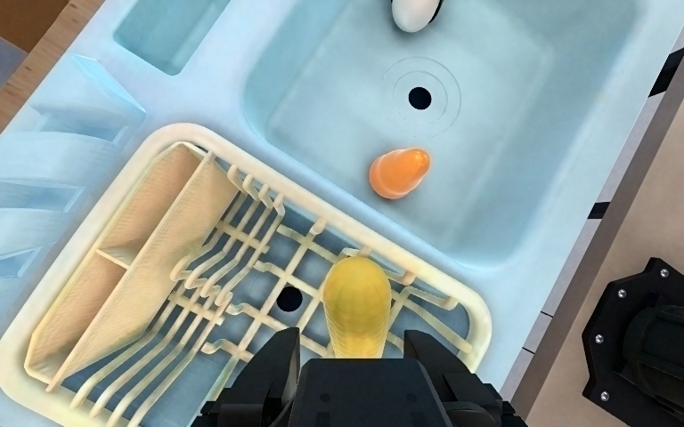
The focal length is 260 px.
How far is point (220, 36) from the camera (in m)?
0.124
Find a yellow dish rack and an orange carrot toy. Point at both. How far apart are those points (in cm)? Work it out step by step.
Yellow dish rack: pixel (150, 206), depth ≈ 12.2 cm
Orange carrot toy: pixel (388, 179), depth ≈ 15.9 cm
Gap across the image ≈ 11.9 cm
Depth gap = 15.9 - 12.2 = 3.7 cm
Distance = sqrt(gap across the image^2 + depth gap^2) = sqrt(11.9^2 + 3.7^2) = 12.5 cm
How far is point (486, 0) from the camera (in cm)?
20.2
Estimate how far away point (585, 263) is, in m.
0.277
